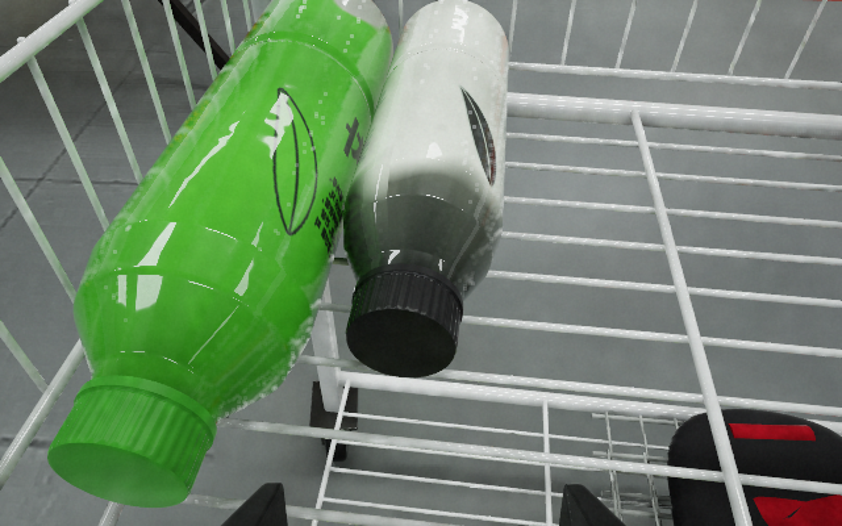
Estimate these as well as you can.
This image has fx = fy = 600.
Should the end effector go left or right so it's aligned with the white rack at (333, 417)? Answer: Left
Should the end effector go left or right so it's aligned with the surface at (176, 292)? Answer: Left
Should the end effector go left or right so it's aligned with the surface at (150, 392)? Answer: Left
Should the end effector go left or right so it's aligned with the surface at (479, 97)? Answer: Right
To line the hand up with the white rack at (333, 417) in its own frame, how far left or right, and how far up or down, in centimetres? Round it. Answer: Left by 8 centimetres, down by 26 centimetres
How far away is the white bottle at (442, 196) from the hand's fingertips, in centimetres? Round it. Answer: 10 centimetres
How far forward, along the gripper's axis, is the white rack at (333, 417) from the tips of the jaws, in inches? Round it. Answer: 14 inches
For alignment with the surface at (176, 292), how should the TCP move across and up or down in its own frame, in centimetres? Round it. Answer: Left by 6 centimetres, up by 2 centimetres
